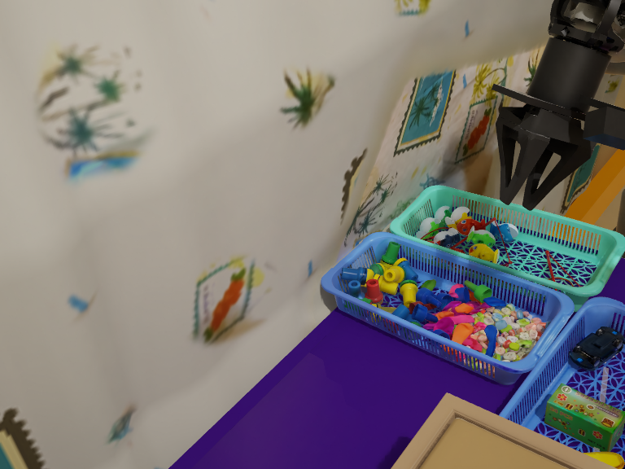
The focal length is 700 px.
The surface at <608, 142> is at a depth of 571 millimetres.
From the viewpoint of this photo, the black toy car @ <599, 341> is 767 millimetres away.
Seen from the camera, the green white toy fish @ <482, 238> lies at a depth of 932 millimetres.
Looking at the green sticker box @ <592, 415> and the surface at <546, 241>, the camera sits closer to the green sticker box @ <592, 415>.
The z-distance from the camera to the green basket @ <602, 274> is 814 millimetres.
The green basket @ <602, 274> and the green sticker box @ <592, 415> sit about 203 millimetres from each other.
